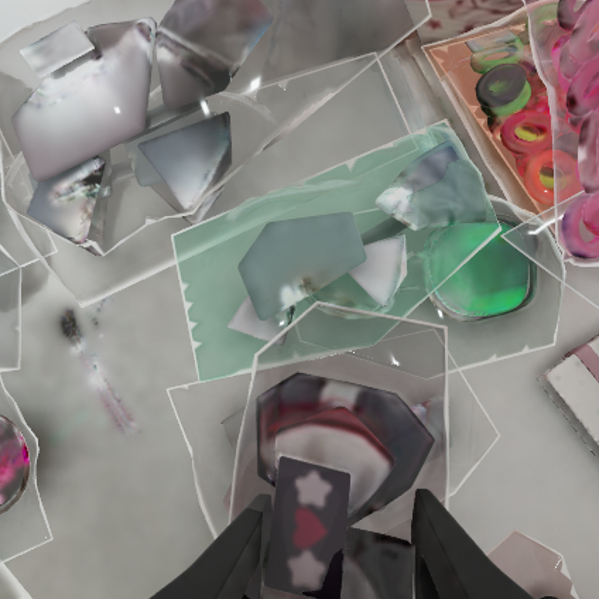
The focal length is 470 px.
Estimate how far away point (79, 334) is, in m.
0.200
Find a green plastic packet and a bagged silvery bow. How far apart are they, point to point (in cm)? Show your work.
Green plastic packet: pixel (349, 211), depth ≈ 16.2 cm
Bagged silvery bow: pixel (240, 55), depth ≈ 14.6 cm
Gap in the image plane ≈ 5.6 cm
Depth gap = 16.2 − 14.6 = 1.6 cm
Distance = √(gap in the image plane² + depth gap²) = √(5.6² + 1.6²) = 5.8 cm
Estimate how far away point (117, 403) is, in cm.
19.4
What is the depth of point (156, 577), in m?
0.180
